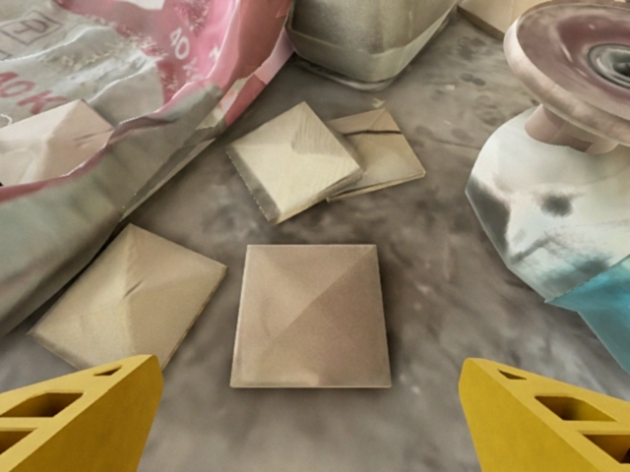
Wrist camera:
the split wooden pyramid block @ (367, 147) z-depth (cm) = 19.7
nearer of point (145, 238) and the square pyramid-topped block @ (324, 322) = square pyramid-topped block @ (324, 322)
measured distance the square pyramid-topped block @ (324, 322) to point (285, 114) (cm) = 14.1
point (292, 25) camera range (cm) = 23.1
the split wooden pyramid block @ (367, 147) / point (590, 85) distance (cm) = 11.4
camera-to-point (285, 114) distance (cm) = 20.6
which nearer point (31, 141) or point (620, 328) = point (620, 328)
